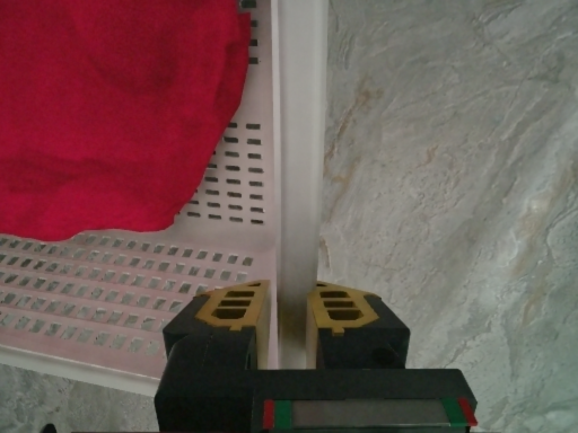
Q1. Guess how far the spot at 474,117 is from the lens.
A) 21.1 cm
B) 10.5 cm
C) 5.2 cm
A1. A

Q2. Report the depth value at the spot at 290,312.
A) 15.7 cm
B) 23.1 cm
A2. A

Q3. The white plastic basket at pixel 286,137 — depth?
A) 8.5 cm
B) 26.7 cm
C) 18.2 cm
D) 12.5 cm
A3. D

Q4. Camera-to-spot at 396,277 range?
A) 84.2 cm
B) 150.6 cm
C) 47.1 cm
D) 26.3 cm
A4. D

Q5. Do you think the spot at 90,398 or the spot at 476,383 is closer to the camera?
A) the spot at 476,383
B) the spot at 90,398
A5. A

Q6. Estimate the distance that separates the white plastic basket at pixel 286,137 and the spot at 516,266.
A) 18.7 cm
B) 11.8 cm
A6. A

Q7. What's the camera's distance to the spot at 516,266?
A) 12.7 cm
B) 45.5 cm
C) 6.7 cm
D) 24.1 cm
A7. D

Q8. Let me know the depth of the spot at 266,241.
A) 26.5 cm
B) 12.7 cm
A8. A

